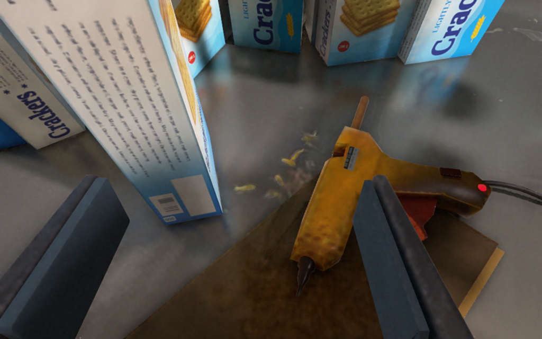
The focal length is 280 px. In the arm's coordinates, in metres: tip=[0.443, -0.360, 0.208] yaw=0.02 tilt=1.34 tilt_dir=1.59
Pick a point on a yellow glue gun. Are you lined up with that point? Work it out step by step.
Yellow glue gun: pixel (317, 252)
Spot straight below the gripper: (262, 300)
Error right in the image ≈ 0.045 m
Error up in the image ≈ 0.030 m
Image right, in the arm's axes = (cos(yaw), sin(yaw)) = (cos(0.02), sin(0.02)) = (1.000, 0.020)
Image up, in the arm's axes = (-sin(yaw), cos(yaw)) = (-0.020, 1.000)
Move = error right * image right + error up * image up = 0.045 * (1.000, 0.020) + 0.030 * (-0.020, 1.000) = (0.044, 0.031) m
New position = tip + move = (0.443, -0.360) + (0.044, 0.031) = (0.487, -0.329) m
Distance to move = sqrt(0.044^2 + 0.031^2) = 0.054 m
Lined up (within 0.02 m)? 0.054 >= 0.02, so no
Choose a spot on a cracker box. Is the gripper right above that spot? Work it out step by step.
Cracker box: pixel (137, 94)
Spot straight below the gripper: (262, 300)
Error right in the image ≈ -0.061 m
Error up in the image ≈ 0.074 m
Image right, in the arm's axes = (cos(yaw), sin(yaw)) = (cos(0.02), sin(0.02)) = (1.000, 0.020)
Image up, in the arm's axes = (-sin(yaw), cos(yaw)) = (-0.020, 1.000)
Move = error right * image right + error up * image up = -0.061 * (1.000, 0.020) + 0.074 * (-0.020, 1.000) = (-0.062, 0.073) m
New position = tip + move = (0.443, -0.360) + (-0.062, 0.073) = (0.381, -0.287) m
Distance to move = sqrt((-0.062)^2 + 0.073^2) = 0.096 m
Lined up (within 0.02 m)? 0.096 >= 0.02, so no
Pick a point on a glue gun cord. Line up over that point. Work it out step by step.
Glue gun cord: pixel (516, 187)
Spot straight below the gripper: (262, 300)
Error right in the image ≈ 0.250 m
Error up in the image ≈ 0.100 m
Image right, in the arm's axes = (cos(yaw), sin(yaw)) = (cos(0.02), sin(0.02)) = (1.000, 0.020)
Image up, in the arm's axes = (-sin(yaw), cos(yaw)) = (-0.020, 1.000)
Move = error right * image right + error up * image up = 0.250 * (1.000, 0.020) + 0.100 * (-0.020, 1.000) = (0.248, 0.105) m
New position = tip + move = (0.443, -0.360) + (0.248, 0.105) = (0.691, -0.255) m
Distance to move = sqrt(0.248^2 + 0.105^2) = 0.269 m
Lined up before the move (within 0.02 m)? 0.269 >= 0.02, so no
